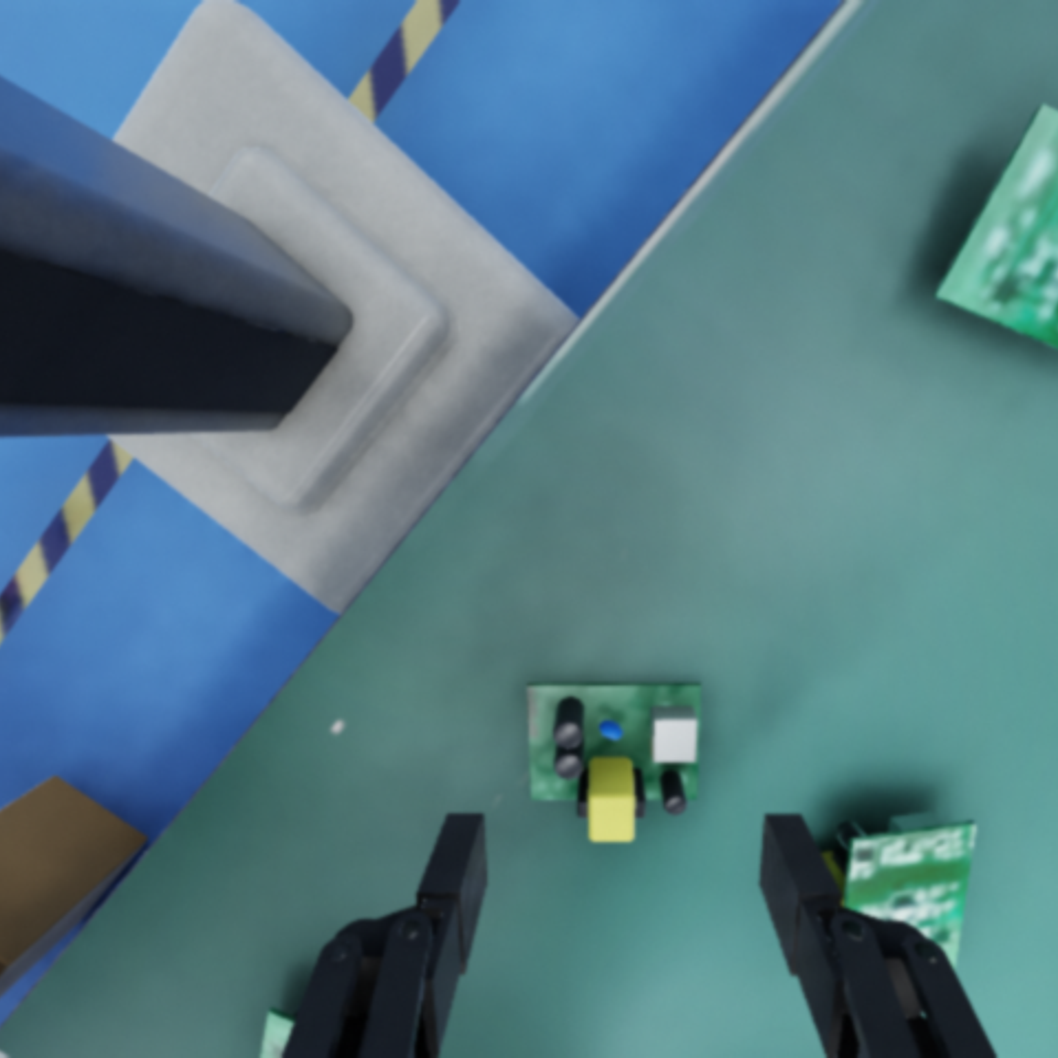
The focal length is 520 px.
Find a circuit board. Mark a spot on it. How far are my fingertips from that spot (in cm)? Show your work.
Where the fingertips would meet: pixel (624, 854), depth ~ 11.3 cm
Circuit board: pixel (640, 761), depth ~ 14.8 cm
Forward = object depth - fingertip depth = 14.8 - 11.3 = 3.5 cm
Right of the fingertips ~ 0.6 cm
Down from the fingertips ~ -0.4 cm
Total distance = sqrt(forward**2 + right**2 + down**2) = sqrt(3.5**2 + 0.6**2 + (-0.4)**2) = 3.6 cm
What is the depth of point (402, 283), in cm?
56.1
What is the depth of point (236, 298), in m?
0.39
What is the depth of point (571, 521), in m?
0.14
